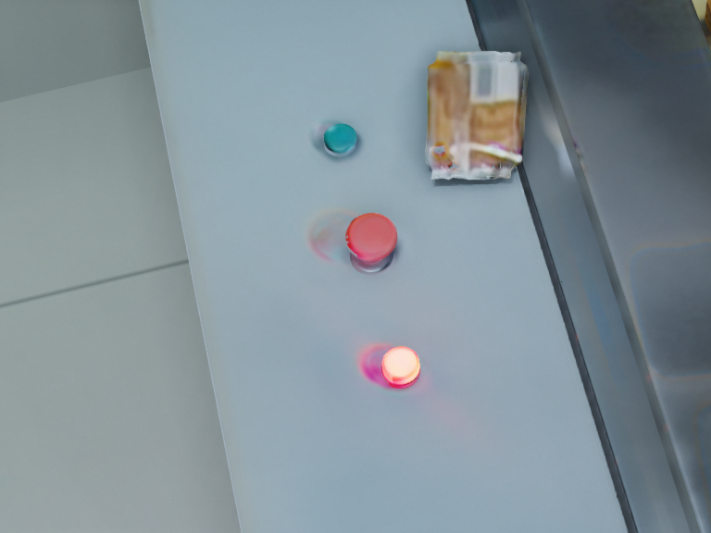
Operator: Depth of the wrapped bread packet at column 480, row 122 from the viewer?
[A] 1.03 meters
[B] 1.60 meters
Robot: [B]
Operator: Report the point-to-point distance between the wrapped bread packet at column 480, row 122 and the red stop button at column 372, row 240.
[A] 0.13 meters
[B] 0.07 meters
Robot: [A]
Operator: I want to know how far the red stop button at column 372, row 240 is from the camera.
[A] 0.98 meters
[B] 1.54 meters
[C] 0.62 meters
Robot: [B]
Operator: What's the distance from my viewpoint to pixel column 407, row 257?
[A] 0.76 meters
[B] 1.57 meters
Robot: [B]
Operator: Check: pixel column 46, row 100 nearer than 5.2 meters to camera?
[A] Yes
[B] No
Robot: [A]
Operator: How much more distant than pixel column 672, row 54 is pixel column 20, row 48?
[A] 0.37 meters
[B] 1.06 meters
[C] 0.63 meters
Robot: [B]
